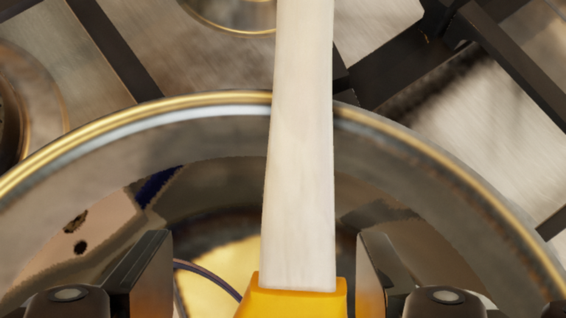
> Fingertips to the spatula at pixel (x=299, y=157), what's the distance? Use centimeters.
2.8 centimeters.
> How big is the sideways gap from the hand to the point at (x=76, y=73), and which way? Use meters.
Left by 0.123 meters.
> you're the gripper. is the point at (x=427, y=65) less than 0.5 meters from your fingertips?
Yep.
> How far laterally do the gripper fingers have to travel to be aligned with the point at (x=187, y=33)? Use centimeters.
Left by 5.6 centimeters.
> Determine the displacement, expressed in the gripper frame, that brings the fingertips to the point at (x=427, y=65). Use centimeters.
Right by 7.9 centimeters; up by 4.5 centimeters; forward by 18.1 centimeters.
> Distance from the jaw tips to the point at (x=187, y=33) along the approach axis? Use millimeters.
247 millimeters.
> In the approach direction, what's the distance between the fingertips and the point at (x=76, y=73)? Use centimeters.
23.3 centimeters.
